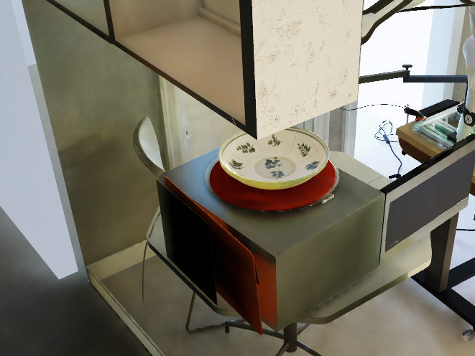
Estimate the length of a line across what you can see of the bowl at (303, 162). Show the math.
True span ~ 32.1 cm
Edge pixels: (220, 163), (328, 154)
Apparent span = sqrt((328 - 220)**2 + (163 - 154)**2) = 108 px
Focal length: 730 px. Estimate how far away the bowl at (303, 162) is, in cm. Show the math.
Distance from the camera = focal length * true span / apparent span = 730 * 32.1 / 108 = 217.0 cm
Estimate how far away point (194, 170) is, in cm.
225.0
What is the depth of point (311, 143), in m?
2.239
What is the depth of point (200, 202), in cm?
211.7
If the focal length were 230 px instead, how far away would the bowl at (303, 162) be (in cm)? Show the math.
Distance from the camera = focal length * true span / apparent span = 230 * 32.1 / 108 = 68.4 cm
